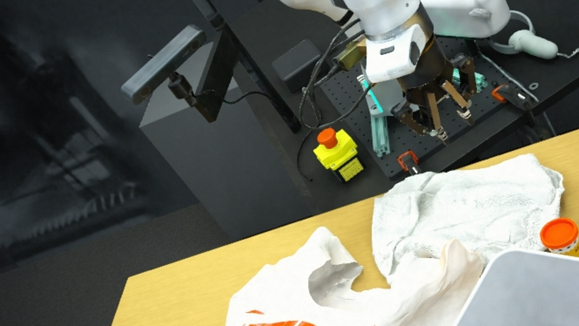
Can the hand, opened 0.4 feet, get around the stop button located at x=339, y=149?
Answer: Yes.
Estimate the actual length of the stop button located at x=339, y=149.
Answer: Approximately 0.4 feet.
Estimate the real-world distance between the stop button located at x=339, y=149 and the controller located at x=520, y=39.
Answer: Approximately 1.4 feet.
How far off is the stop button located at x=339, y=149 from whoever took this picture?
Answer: Approximately 5.1 feet.
